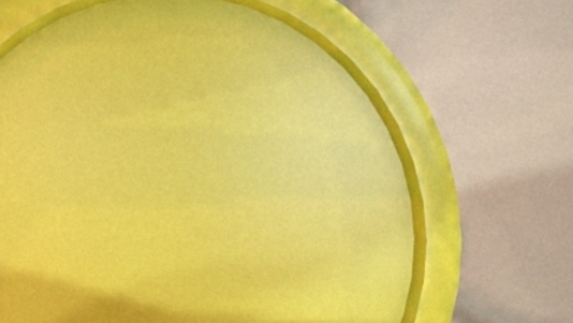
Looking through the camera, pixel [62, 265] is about 93 mm away.
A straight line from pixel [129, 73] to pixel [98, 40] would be 5 mm long.
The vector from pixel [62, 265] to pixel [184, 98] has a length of 24 mm.
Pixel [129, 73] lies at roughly 94 mm from the camera.
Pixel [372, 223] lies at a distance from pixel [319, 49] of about 21 mm.
